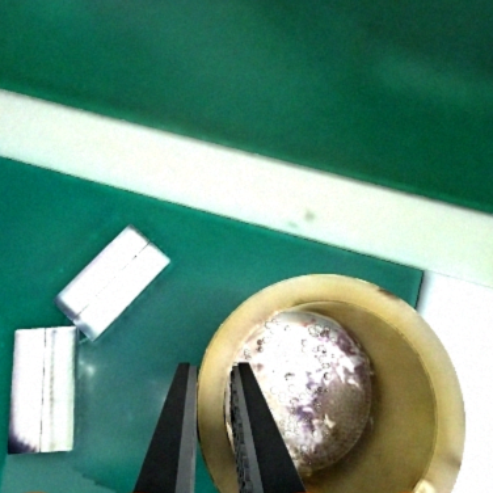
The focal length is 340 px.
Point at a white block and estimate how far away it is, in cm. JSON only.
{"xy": [46, 407], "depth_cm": 19.1}
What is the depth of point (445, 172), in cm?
23.0
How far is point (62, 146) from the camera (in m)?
0.234
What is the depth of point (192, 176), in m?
0.227
